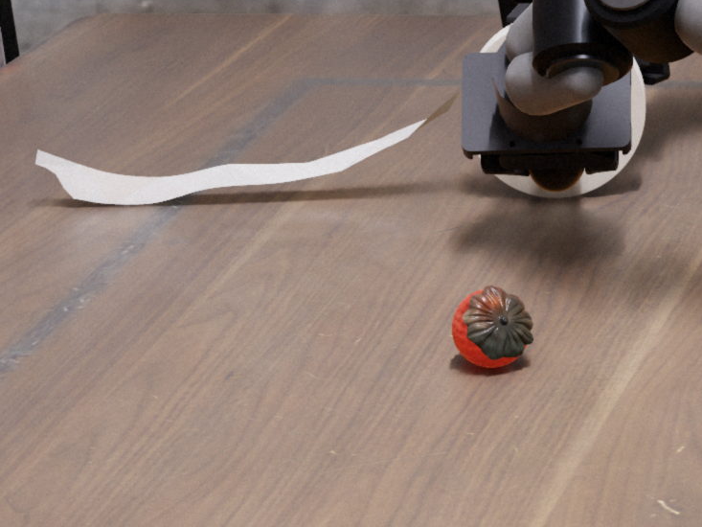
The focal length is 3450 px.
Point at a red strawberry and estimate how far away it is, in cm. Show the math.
Location: (496, 332)
Endpoints: (469, 295), (513, 361)
Apparent span = √((513 − 469)² + (361 − 295)²) = 79 px
Real span ≈ 4.4 cm
Depth = focal length × real span / apparent span = 3450 × 4.4 / 79 = 192.2 cm
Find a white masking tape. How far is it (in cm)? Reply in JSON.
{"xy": [80, 185], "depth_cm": 226.2}
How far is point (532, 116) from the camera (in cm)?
203.5
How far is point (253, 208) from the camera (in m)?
2.242
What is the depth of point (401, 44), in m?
2.676
